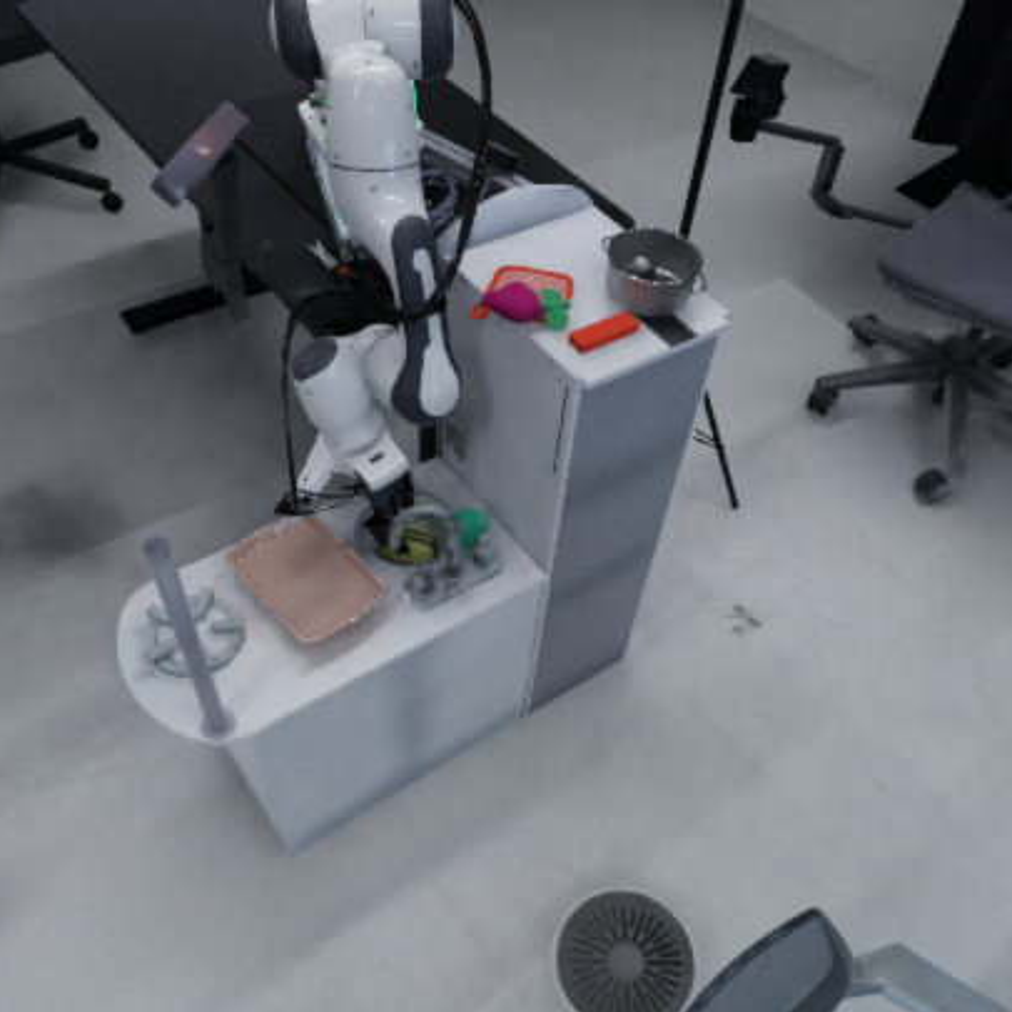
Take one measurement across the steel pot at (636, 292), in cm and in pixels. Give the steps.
Real span ~ 12.8 cm
Edges: (606, 276), (702, 266)
Span in pixels = sqrt((702 - 606)**2 + (276 - 266)**2) = 97 px
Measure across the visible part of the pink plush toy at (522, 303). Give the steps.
Real span ~ 10.9 cm
Edges: (483, 296), (567, 312)
Span in pixels = sqrt((567 - 483)**2 + (312 - 296)**2) = 86 px
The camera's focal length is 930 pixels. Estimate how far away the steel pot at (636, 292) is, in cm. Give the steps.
Distance from the camera = focal length * real span / span in pixels = 930 * 12.8 / 97 = 122.7 cm
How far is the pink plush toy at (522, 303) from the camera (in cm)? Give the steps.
Distance from the camera = focal length * real span / span in pixels = 930 * 10.9 / 86 = 117.9 cm
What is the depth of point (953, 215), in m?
2.029
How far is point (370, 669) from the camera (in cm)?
128.5
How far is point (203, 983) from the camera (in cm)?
143.8
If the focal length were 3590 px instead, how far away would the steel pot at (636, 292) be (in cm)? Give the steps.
Distance from the camera = focal length * real span / span in pixels = 3590 * 12.8 / 97 = 473.7 cm
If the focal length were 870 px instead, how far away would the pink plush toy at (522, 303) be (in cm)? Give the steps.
Distance from the camera = focal length * real span / span in pixels = 870 * 10.9 / 86 = 110.3 cm
